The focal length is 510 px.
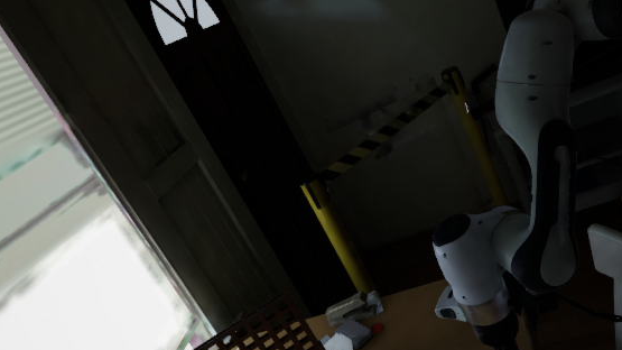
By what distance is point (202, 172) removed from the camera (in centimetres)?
191.4

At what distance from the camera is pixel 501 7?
216.4 cm

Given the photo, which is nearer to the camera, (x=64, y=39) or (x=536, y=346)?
(x=536, y=346)

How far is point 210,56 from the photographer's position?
90.69 inches

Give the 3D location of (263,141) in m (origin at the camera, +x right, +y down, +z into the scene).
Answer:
(-0.231, -0.164, 2.520)

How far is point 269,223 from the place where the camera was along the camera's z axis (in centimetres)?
227.5

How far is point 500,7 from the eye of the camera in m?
2.165

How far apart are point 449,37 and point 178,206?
1.622m

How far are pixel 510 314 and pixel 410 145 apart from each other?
80.10 inches

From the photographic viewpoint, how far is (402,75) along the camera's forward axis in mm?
2670

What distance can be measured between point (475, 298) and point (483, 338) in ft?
0.314

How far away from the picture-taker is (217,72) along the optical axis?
231.9 centimetres

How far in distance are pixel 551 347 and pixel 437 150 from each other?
1.228m

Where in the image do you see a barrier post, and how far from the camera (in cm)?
(313, 193), 162.8 cm

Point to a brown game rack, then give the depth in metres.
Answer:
(282, 295), 1.141 metres

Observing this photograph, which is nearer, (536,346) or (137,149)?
(536,346)

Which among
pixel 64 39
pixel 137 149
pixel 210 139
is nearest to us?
pixel 64 39

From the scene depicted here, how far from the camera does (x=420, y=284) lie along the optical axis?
8.597ft

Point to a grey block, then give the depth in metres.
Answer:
[364,334], 1.251 metres

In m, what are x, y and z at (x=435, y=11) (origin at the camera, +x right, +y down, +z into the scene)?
(0.626, -0.820, 2.497)
